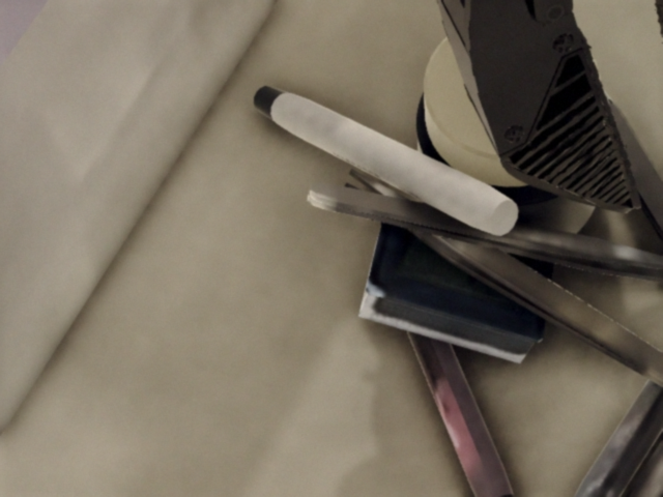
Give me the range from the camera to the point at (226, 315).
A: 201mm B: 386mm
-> B
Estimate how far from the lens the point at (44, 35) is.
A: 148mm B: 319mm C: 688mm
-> B
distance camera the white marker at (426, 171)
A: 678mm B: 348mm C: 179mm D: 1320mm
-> B
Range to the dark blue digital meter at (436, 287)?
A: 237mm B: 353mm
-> B
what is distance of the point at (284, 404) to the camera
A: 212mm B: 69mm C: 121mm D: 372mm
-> D
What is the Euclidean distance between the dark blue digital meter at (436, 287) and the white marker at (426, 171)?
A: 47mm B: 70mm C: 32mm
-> C
